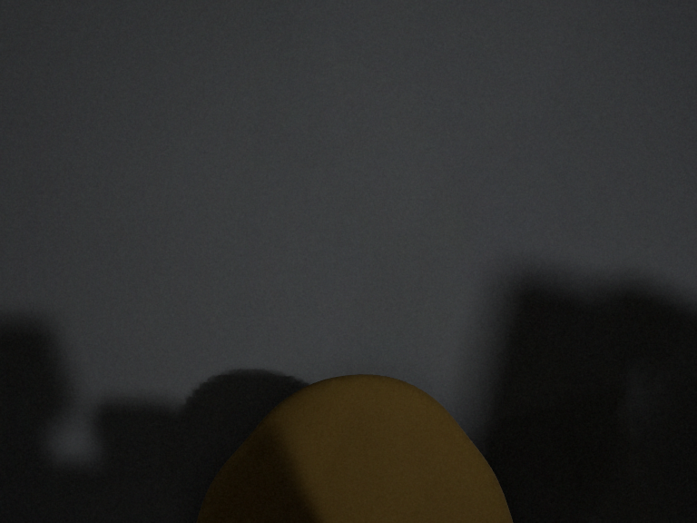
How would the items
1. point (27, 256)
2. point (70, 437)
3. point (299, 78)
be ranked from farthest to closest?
1. point (299, 78)
2. point (27, 256)
3. point (70, 437)

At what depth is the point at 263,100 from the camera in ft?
0.862

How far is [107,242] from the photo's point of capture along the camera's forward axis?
0.243 metres

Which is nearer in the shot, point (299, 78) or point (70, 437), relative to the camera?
point (70, 437)

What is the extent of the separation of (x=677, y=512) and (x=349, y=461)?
0.101 metres

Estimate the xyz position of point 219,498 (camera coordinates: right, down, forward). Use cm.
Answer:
(-2.7, 4.9, 17.0)

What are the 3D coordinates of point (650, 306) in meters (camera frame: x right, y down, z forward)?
(0.086, 0.013, 0.235)

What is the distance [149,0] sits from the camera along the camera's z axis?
0.914 ft

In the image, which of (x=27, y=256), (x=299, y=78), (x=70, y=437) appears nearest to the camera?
(x=70, y=437)

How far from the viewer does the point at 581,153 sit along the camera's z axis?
25.5 cm

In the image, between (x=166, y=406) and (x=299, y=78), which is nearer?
(x=166, y=406)

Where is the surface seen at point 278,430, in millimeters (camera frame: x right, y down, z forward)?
(-14, 34, 167)

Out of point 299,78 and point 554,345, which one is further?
point 299,78

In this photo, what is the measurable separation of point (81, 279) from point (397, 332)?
0.093 metres

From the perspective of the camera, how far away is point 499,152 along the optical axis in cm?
25.5

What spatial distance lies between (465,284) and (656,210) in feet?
0.208

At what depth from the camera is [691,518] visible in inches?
8.35

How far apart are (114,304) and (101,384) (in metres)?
0.023

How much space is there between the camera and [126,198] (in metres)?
0.249

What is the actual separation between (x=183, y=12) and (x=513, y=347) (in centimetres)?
15.5

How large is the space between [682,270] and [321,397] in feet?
0.423

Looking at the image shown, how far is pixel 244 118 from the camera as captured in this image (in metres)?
0.260

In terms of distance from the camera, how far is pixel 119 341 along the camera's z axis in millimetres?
231
